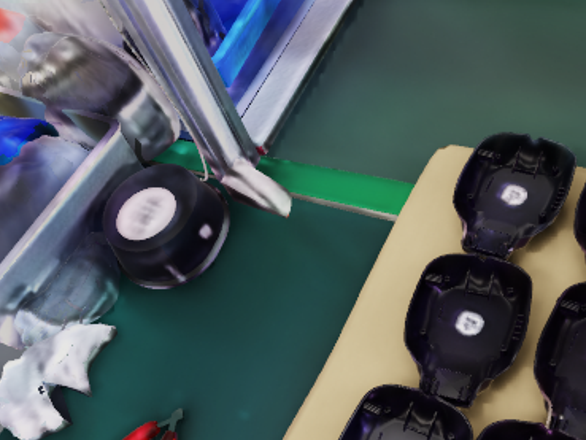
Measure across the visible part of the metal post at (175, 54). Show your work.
Actual size ≈ 5.0 cm
Edge pixels: (150, 70), (201, 39)
Apparent size = sqrt((201 - 150)^2 + (70 - 39)^2) = 60 px
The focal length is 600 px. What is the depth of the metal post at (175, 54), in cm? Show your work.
Distance = focal length * actual size / apparent size = 600 * 5.0 / 60 = 50.0 cm
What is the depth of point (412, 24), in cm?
73.2
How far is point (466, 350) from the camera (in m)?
0.48
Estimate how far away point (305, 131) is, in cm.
68.5
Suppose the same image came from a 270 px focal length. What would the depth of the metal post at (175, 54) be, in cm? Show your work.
Distance = focal length * actual size / apparent size = 270 * 5.0 / 60 = 22.5 cm
